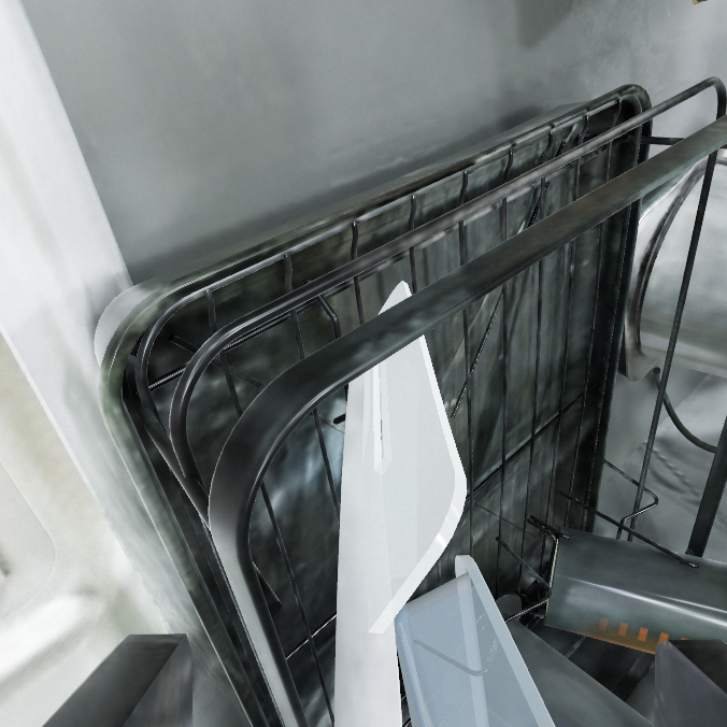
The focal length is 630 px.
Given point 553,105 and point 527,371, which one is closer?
point 553,105

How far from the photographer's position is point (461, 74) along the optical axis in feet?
0.911

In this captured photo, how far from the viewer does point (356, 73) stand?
240 mm

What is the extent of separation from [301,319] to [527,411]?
21.6 centimetres

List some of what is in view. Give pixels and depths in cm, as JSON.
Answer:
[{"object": "container lid", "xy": [382, 510], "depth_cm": 9.1}, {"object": "black dish rack", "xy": [444, 300], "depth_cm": 12.0}]

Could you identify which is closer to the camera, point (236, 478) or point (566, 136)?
point (236, 478)

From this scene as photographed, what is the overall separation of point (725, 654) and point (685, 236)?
16.73 inches

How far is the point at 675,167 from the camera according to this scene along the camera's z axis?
0.163 meters

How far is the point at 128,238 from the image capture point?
20.3 cm

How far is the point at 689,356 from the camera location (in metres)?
0.457

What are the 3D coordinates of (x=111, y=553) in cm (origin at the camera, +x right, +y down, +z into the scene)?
(-15.1, 11.4, 37.5)

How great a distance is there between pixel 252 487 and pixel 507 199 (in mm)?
201

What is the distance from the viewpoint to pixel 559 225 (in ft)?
0.464

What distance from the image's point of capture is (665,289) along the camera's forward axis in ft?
1.432

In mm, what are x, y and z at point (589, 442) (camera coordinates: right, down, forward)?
(160, 56, 439)

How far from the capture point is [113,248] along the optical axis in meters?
0.199

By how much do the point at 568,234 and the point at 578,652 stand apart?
0.445m

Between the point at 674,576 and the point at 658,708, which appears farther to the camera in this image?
the point at 674,576
